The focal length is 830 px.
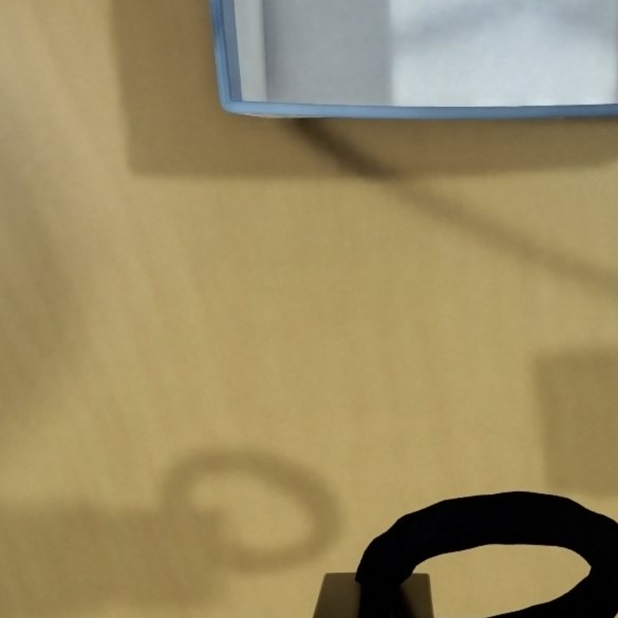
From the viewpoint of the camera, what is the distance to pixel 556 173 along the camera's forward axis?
0.224 metres

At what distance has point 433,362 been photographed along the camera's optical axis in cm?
23.6

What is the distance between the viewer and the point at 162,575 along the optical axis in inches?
10.10

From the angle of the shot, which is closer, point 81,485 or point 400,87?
point 400,87

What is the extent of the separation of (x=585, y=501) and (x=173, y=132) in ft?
0.519

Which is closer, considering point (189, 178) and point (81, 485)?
point (189, 178)

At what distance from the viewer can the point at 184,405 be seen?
245mm

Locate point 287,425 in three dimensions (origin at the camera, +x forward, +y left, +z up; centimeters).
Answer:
(24.4, 0.6, -3.4)

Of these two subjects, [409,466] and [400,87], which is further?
[409,466]

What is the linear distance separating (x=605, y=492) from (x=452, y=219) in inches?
3.74

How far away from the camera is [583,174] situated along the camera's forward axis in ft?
0.732

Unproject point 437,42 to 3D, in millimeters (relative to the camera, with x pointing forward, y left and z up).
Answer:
(217, -33, 67)

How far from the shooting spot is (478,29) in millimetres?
216

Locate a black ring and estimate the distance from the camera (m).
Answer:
(598,595), 0.139 m

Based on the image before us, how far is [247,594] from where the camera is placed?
25.6cm

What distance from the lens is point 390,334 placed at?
0.236 m

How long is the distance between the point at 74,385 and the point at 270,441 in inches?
2.29

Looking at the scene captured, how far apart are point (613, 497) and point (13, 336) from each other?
0.181 metres
